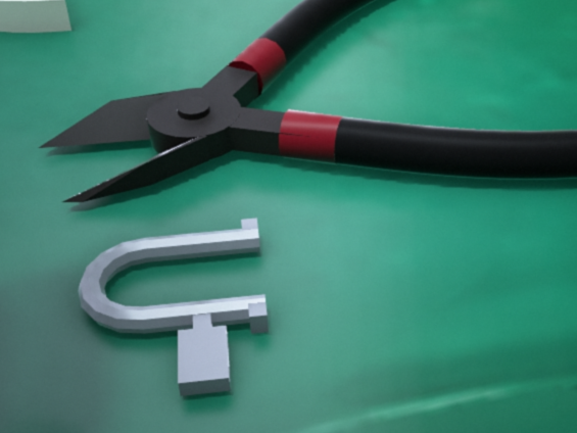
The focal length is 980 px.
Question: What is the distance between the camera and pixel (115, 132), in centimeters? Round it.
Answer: 22 centimeters

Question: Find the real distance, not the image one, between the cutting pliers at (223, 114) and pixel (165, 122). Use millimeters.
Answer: 12 millimeters

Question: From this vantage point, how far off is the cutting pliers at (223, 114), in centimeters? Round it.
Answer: 21 centimeters

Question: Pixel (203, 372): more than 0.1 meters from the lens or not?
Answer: Yes

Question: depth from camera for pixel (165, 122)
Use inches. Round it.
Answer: 8 inches

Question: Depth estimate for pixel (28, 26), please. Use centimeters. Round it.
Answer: 26 centimeters

